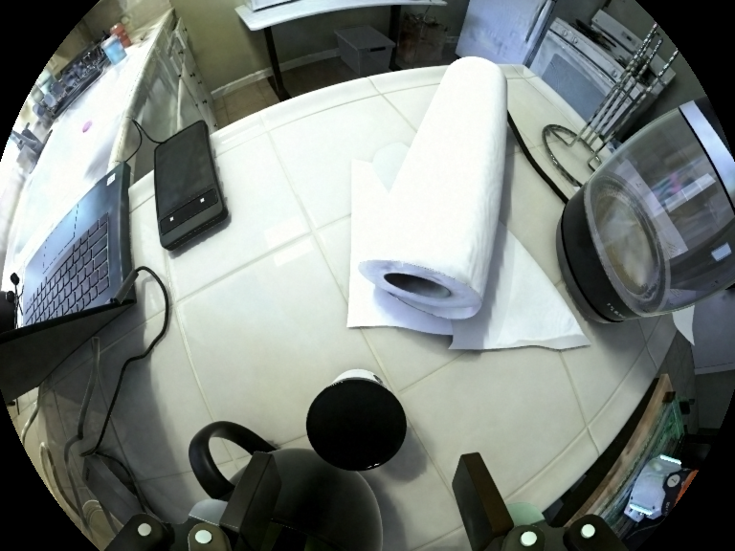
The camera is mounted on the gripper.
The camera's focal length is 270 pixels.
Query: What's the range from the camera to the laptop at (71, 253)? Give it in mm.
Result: 189 millimetres
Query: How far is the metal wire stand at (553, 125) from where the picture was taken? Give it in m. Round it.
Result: 0.29 metres
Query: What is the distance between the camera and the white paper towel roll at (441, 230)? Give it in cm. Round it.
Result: 14 centimetres
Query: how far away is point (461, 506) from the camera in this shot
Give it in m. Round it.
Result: 0.07 metres
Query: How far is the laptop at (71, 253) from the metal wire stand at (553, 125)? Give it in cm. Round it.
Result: 71 centimetres
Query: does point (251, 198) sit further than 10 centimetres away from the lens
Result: yes
